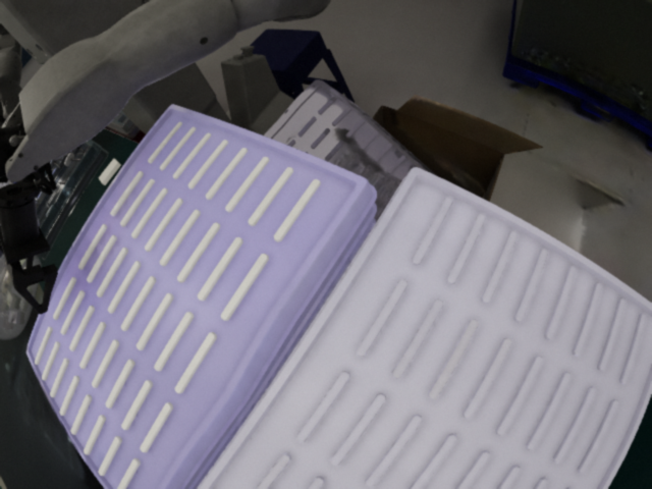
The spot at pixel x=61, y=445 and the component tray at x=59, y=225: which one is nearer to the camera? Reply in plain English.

The nearer one is the spot at pixel x=61, y=445.

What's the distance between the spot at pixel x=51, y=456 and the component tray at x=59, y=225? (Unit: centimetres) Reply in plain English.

roughly 52.4 centimeters

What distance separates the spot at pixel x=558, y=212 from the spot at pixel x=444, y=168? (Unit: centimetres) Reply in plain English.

Approximately 61.0 centimeters.

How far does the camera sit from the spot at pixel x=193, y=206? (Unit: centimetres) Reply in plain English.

The camera is 37.3 centimeters from the spot at pixel x=193, y=206.

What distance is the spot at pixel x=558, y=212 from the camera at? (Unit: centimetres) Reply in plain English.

The spot at pixel x=558, y=212 sits about 106.5 centimeters away.

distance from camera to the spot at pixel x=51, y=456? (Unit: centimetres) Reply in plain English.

Depth: 36.5 centimeters.

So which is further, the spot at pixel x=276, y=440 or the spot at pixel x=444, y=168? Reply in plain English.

the spot at pixel x=444, y=168

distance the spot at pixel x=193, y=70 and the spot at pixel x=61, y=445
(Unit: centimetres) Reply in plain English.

Around 83.3 centimeters, point to point.

